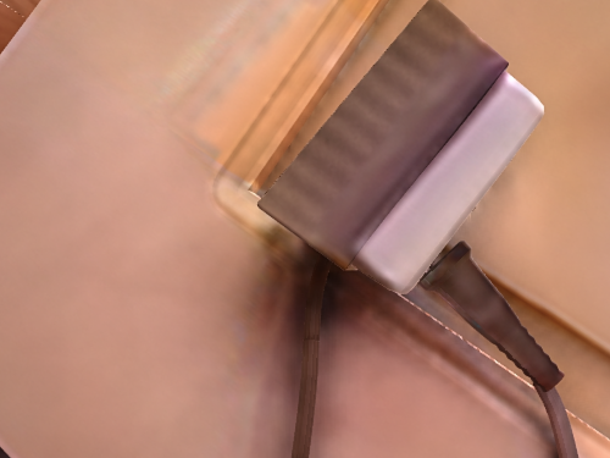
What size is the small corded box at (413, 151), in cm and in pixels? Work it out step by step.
Physical size ~ 8.2 cm
Endpoints: (325, 256), (497, 52)
Apparent size = sqrt((497 - 325)**2 + (256 - 52)**2) = 267 px
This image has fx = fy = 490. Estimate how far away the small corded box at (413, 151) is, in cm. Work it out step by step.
Depth = focal length * physical size / apparent size = 490 * 8.2 / 267 = 15.0 cm
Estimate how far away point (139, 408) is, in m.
0.187
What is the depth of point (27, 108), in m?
0.225
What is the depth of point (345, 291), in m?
0.185
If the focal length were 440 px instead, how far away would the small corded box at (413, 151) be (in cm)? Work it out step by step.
Depth = focal length * physical size / apparent size = 440 * 8.2 / 267 = 13.5 cm
